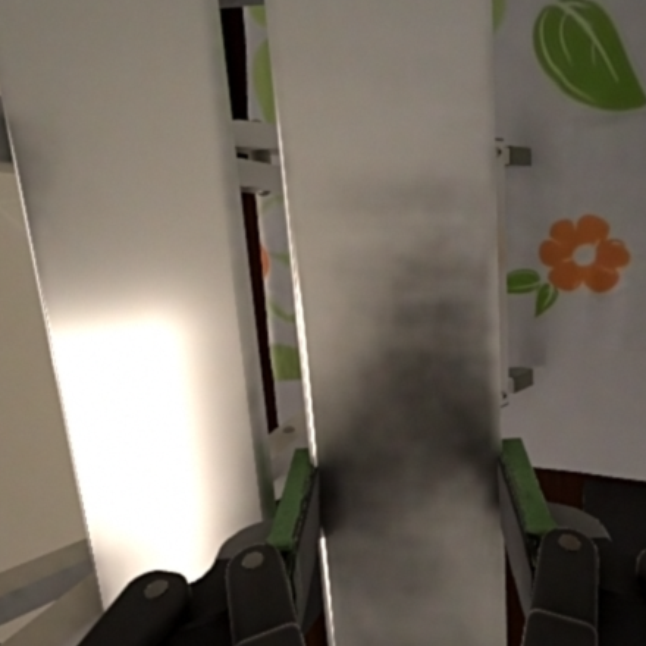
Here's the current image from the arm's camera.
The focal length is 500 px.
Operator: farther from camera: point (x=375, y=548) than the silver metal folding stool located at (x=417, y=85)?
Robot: yes
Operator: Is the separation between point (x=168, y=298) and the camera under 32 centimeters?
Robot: yes
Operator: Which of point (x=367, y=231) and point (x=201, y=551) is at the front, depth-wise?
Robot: Point (x=367, y=231) is closest.
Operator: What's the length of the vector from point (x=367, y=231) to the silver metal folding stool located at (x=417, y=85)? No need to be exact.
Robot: That's roughly 4 centimeters.
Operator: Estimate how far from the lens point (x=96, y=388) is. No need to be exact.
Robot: 15 centimeters or so.
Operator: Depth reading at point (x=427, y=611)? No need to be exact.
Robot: Point (x=427, y=611) sits about 15 centimeters away.
